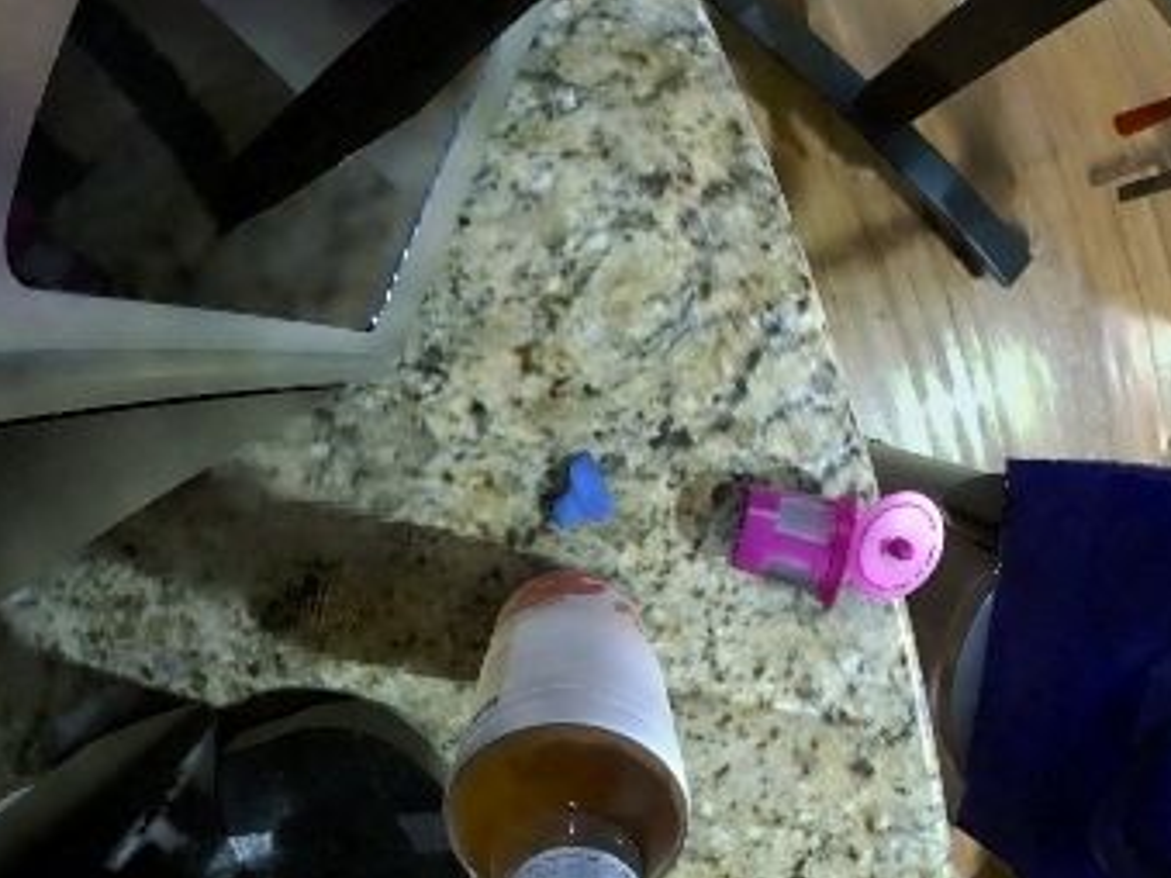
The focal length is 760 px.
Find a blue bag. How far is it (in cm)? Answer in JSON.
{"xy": [1141, 634], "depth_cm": 38.2}
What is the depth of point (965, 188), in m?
1.018
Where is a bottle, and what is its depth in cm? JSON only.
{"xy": [537, 789], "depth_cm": 16.9}
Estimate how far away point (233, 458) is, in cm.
31.5
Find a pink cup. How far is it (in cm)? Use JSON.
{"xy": [896, 558], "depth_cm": 32.2}
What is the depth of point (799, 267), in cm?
30.6
